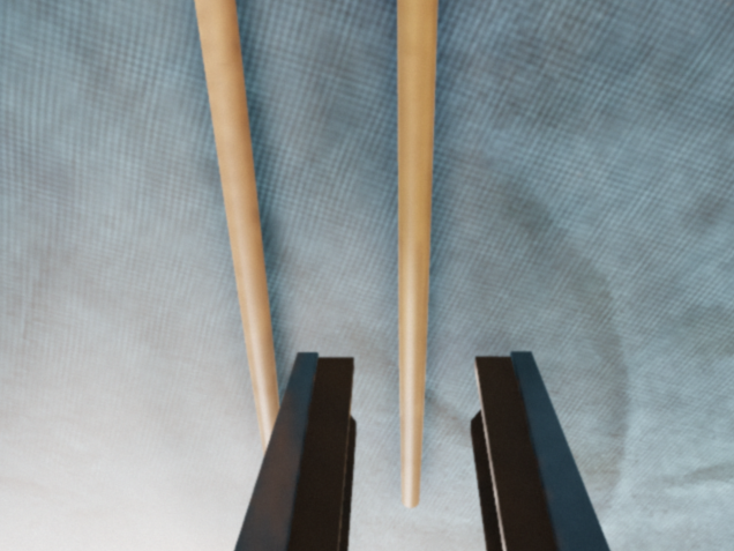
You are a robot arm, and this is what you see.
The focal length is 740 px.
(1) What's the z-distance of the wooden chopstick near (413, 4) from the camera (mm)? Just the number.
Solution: 121
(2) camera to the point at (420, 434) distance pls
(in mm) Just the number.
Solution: 190
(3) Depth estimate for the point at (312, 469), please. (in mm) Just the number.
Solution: 126
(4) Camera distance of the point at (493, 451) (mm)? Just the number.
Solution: 129
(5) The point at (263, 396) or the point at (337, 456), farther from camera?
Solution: point at (263, 396)
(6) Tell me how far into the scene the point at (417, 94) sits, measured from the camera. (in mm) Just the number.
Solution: 131
